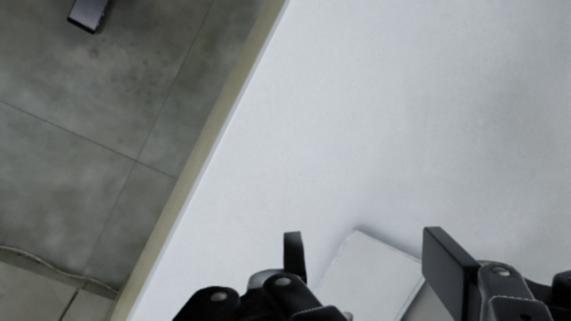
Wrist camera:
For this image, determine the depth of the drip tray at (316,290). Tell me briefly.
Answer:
Roughly 386 mm.
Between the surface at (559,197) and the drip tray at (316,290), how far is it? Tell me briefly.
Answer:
~282 mm
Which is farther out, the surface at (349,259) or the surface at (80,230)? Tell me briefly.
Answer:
The surface at (80,230) is deeper.
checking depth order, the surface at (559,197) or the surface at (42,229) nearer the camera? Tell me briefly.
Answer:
The surface at (559,197), by the look of it.
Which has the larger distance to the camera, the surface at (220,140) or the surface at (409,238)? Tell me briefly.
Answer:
Looks like the surface at (409,238).
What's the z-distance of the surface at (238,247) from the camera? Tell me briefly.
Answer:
Maybe 383 mm.
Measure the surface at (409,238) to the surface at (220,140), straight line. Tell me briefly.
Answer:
About 218 mm.
